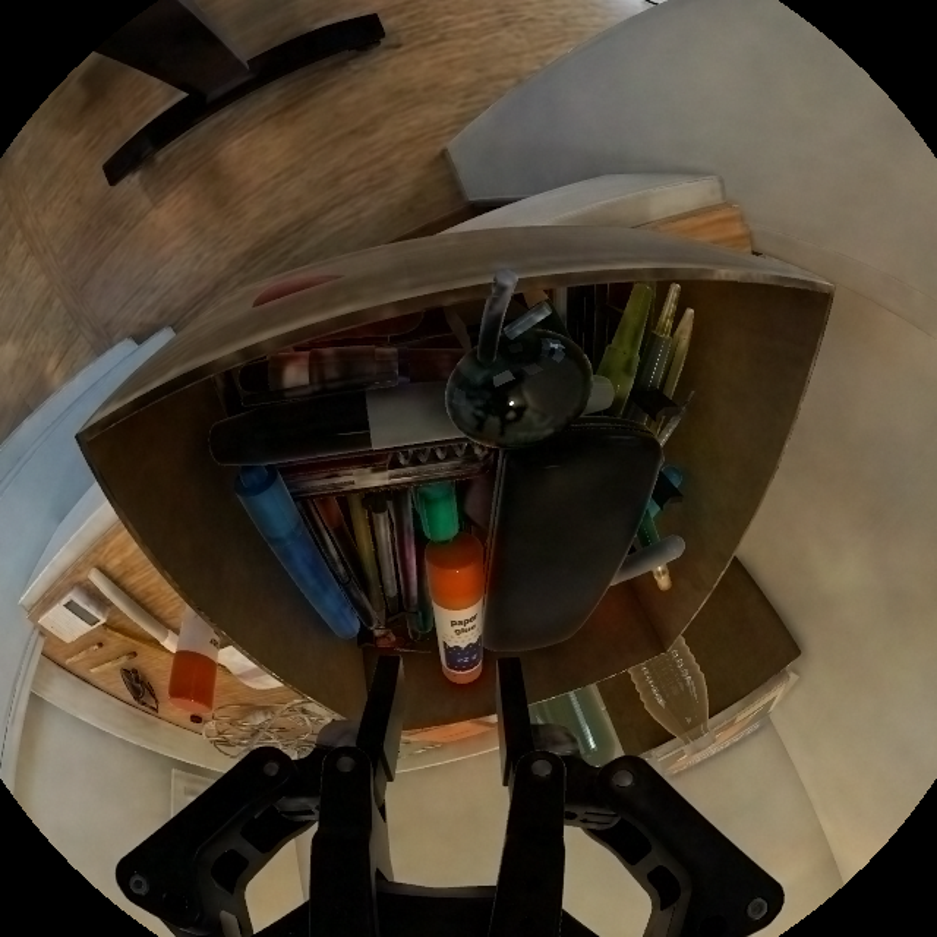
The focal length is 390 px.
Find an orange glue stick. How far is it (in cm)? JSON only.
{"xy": [457, 634], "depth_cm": 18.2}
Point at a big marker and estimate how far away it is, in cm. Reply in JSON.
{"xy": [330, 415], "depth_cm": 10.1}
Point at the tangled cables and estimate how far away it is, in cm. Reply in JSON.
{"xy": [286, 706], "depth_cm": 33.8}
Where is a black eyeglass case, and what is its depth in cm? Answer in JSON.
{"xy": [562, 576], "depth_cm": 15.4}
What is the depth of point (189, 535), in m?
0.091
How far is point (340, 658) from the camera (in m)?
0.192
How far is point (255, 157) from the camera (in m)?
0.540
